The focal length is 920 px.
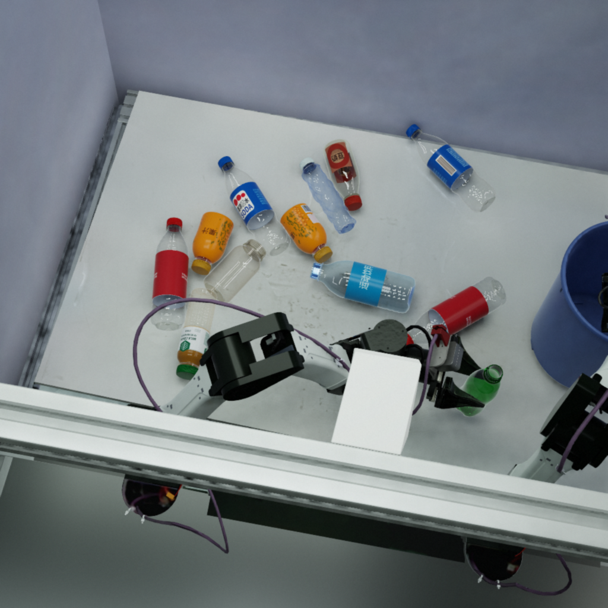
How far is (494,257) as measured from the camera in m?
1.867

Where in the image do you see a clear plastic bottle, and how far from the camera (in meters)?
(450,175), 1.886 meters

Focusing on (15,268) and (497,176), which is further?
(497,176)

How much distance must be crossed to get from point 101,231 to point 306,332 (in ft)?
1.511

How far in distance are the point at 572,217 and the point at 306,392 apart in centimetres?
68.1

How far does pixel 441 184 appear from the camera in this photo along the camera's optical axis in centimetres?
193.6

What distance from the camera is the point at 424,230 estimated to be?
1887 mm

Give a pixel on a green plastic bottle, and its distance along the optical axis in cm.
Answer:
[488,381], 150.3 cm

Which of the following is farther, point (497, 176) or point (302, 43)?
point (497, 176)

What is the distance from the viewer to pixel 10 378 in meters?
1.687

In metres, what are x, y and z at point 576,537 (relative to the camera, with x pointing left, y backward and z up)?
(-0.187, -0.633, -0.160)

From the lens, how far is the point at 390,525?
63.83 inches

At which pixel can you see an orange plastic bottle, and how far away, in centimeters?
(215, 234), 178.5 centimeters

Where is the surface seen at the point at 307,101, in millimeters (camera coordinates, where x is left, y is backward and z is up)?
(-8, -1949, 427)

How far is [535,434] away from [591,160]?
632 millimetres

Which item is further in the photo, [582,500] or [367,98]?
[367,98]

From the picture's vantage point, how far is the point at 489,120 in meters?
1.904

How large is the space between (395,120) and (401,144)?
5.4 centimetres

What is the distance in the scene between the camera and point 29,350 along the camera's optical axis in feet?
5.798

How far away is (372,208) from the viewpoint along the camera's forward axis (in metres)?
1.902
